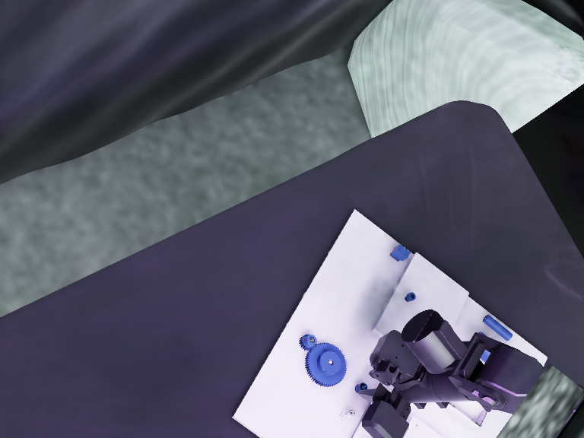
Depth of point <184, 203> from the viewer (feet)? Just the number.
8.7
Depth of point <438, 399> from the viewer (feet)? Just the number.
5.4
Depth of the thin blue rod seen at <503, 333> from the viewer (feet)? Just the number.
6.3
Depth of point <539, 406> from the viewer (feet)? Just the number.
3.7
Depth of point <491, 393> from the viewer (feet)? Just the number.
5.1
